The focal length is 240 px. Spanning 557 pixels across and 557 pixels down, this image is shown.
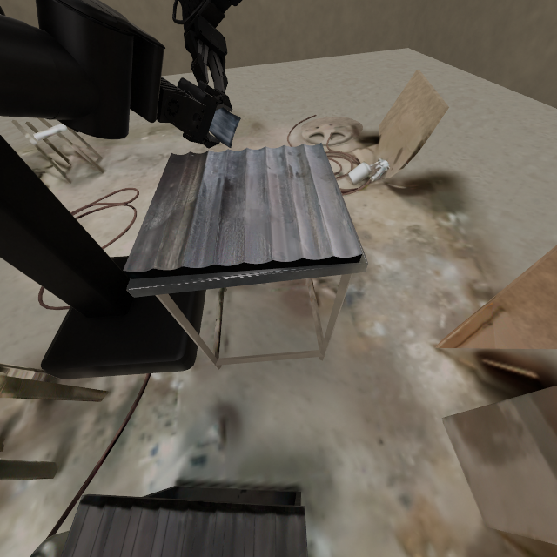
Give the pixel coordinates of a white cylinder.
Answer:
[362,167]

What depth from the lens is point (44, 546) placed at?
0.693m

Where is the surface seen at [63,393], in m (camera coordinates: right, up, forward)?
(-0.782, -0.419, 0.877)

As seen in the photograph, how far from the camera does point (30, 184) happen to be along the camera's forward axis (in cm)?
64.2

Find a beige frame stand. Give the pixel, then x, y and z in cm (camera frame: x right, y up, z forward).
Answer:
(168, 302), at (-28.7, -6.2, 62.9)

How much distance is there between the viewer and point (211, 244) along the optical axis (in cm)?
52.6

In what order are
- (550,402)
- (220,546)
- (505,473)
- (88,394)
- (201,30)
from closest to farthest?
1. (220,546)
2. (201,30)
3. (550,402)
4. (505,473)
5. (88,394)

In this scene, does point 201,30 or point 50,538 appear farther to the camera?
point 50,538

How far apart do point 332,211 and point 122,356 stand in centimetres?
91.2

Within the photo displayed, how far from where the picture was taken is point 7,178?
1.928ft

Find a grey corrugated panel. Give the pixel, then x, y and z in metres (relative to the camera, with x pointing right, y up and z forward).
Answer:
(184,221), at (-0.225, 0.137, 0.582)

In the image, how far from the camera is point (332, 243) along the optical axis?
0.515 meters

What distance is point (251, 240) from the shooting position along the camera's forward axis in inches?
20.93

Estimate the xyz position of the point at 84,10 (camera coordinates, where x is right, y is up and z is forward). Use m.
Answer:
(-0.176, 0.243, 0.219)

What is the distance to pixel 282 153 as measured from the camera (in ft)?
2.468

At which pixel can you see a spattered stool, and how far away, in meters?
(28, 381), 0.769 meters

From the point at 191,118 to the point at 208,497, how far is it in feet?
3.586

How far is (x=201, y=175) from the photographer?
2.272 feet

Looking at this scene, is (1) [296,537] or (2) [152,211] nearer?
(1) [296,537]

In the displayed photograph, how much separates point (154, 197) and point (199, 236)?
208mm

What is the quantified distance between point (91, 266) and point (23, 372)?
552mm
